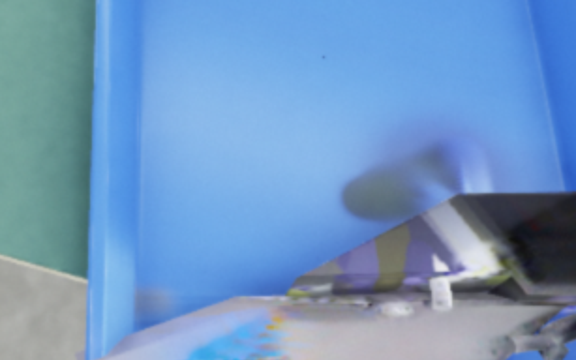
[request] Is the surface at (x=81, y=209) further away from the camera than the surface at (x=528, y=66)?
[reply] Nope.
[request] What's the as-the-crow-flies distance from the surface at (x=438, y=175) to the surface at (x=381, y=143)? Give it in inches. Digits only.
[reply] 1.2
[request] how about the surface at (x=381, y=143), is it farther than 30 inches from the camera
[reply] Nope.
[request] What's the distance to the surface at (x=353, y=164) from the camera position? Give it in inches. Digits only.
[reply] 17.0
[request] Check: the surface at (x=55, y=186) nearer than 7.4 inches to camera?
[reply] Nope.
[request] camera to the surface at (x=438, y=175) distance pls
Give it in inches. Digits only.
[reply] 17.3
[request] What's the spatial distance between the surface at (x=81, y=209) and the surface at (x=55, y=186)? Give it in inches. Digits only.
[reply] 0.6
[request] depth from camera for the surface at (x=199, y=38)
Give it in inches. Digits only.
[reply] 17.5
